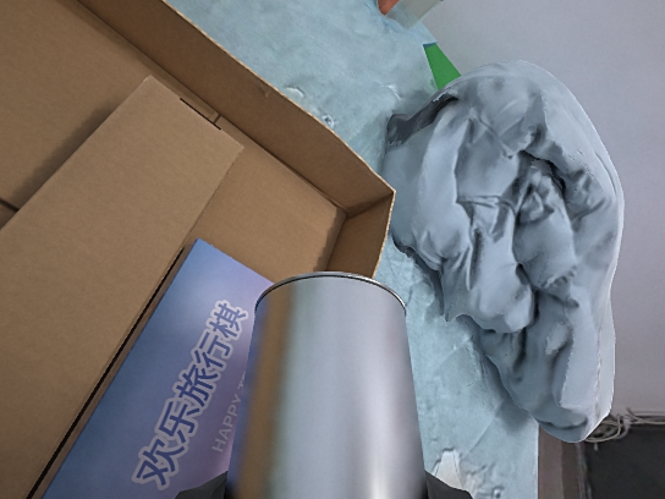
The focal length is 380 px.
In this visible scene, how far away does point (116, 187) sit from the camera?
227 mm

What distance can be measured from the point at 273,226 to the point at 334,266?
71 millimetres

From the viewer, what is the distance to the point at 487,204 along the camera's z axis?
45.9 centimetres

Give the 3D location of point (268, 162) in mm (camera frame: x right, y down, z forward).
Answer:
(-64, -87, 374)

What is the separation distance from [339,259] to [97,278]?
0.214 meters

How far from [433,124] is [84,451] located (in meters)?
0.468

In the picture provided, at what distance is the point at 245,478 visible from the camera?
13.3 cm

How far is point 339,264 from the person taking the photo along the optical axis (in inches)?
14.54

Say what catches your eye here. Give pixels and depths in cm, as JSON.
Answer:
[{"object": "crumpled grey cloth", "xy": [473, 184], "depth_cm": 45.0}, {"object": "clear cylindrical container", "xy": [408, 9], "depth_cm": 61.8}, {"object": "long brown cardboard box", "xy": [108, 202], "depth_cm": 22.2}]

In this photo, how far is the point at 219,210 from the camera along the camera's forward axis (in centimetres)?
33.0

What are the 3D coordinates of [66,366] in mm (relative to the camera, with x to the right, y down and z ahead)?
(-134, 59, 192)

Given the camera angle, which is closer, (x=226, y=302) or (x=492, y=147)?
(x=226, y=302)

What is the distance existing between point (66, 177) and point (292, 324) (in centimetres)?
15.7

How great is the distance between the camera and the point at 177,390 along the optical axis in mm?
244

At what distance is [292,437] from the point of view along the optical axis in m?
0.133

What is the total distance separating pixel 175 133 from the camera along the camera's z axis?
25.8 centimetres

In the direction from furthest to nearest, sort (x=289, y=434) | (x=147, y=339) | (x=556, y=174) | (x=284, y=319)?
(x=556, y=174)
(x=147, y=339)
(x=284, y=319)
(x=289, y=434)

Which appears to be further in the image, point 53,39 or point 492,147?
point 492,147
